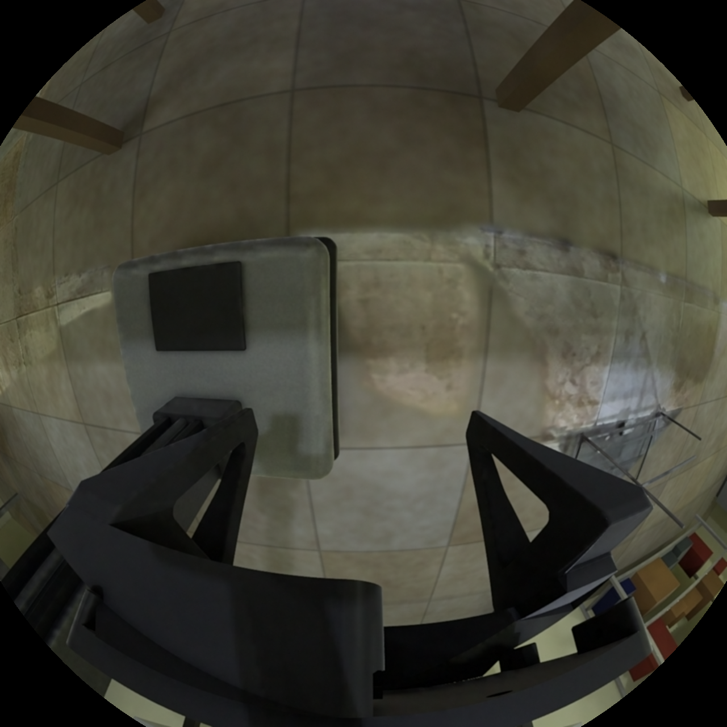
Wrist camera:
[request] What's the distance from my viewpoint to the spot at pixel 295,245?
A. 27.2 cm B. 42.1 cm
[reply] B
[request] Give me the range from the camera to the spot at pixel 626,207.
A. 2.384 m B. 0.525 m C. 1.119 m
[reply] B
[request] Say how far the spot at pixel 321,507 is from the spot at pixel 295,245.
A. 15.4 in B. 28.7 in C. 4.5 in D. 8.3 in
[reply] B
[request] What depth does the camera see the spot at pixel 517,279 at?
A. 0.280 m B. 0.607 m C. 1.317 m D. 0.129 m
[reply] B
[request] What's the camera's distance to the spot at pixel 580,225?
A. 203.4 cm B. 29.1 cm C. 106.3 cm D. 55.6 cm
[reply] D
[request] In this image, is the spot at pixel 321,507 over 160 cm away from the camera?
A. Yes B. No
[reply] B
